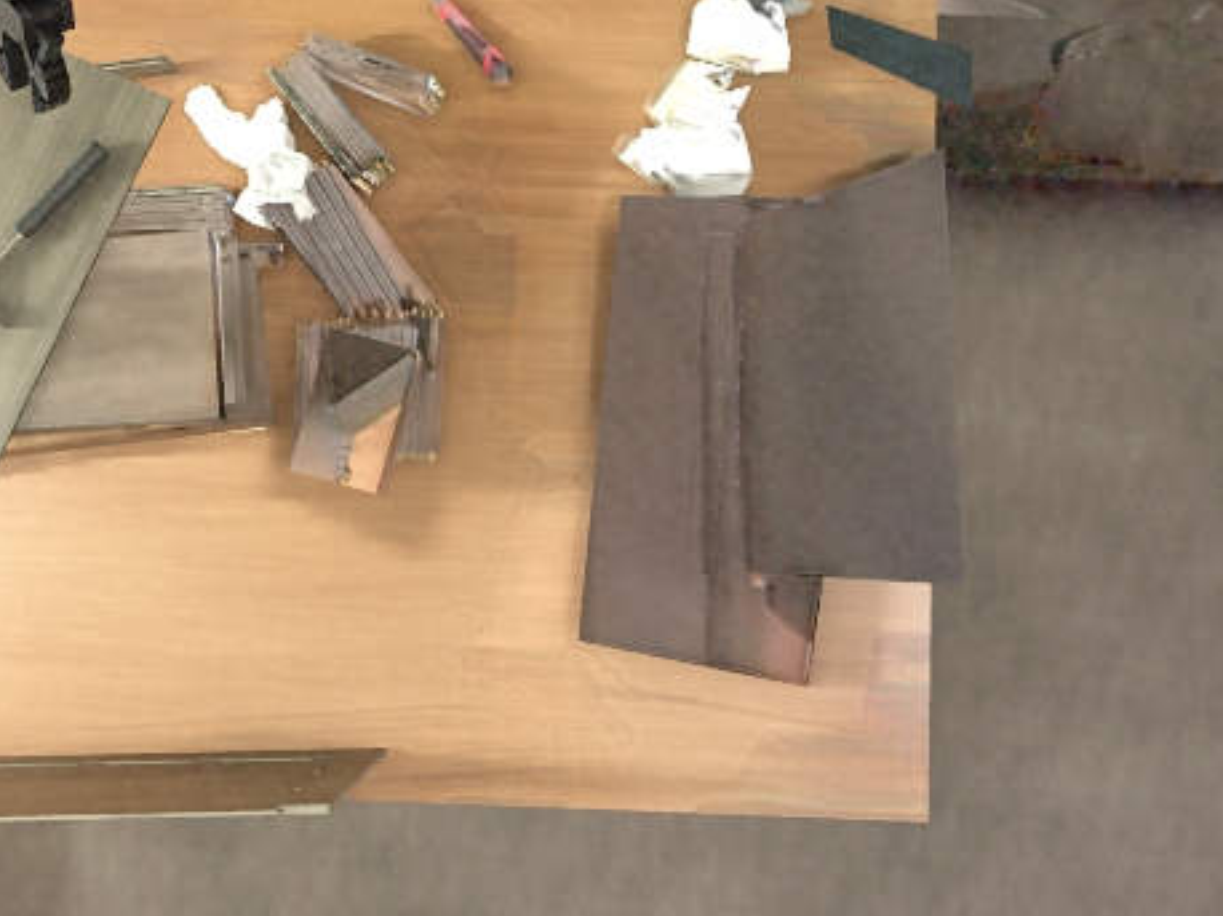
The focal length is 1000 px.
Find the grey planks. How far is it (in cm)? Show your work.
Pixel: (345, 225)
Edge pixels: (317, 280), (384, 229)
Size in pixels = sqrt((384 - 317)**2 + (280 - 229)**2) = 84 px
Actual size ~ 12.0 cm
Distance from the camera = focal length * actual size / size in pixels = 1000 * 12.0 / 84 = 142.9 cm
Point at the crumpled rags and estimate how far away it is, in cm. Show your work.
Pixel: (690, 124)
Edge pixels: (667, 183), (737, 88)
Size in pixels = sqrt((737 - 667)**2 + (183 - 88)**2) = 118 px
Actual size ~ 16.8 cm
Distance from the camera = focal length * actual size / size in pixels = 1000 * 16.8 / 118 = 142.4 cm
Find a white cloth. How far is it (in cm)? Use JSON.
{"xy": [271, 169], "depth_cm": 142.6}
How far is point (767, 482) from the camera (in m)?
1.448
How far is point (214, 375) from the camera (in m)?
1.257
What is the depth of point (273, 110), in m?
1.502
